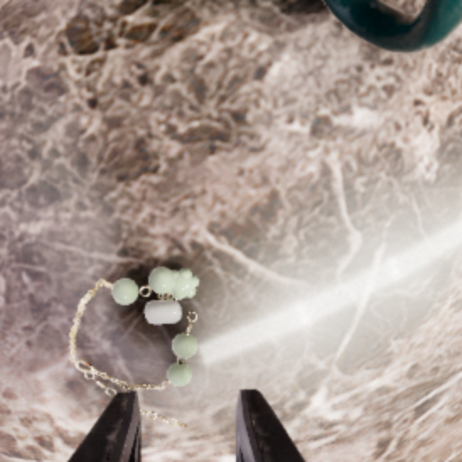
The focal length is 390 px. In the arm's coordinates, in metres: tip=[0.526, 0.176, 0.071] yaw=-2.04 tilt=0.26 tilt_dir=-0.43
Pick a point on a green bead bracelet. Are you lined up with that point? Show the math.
Green bead bracelet: pixel (166, 311)
Spot straight below the gripper: (189, 351)
Offset right in the image: about -0.006 m
Offset up in the image: about 0.019 m
Image right, in the arm's axes = (cos(yaw), sin(yaw)) = (cos(-2.04), sin(-2.04)) = (-0.452, -0.892)
Image up, in the arm's axes = (-sin(yaw), cos(yaw)) = (0.892, -0.452)
Move = offset right * image right + offset up * image up = -0.006 * (-0.452, -0.892) + 0.019 * (0.892, -0.452) = (0.020, -0.003) m
New position = tip + move = (0.526, 0.176) + (0.020, -0.003) = (0.546, 0.173) m
Length of the move = sqrt(0.020^2 + (-0.003)^2) = 0.02022 m
Lined up (within 0.02 m)? 0.02022 >= 0.02, so no
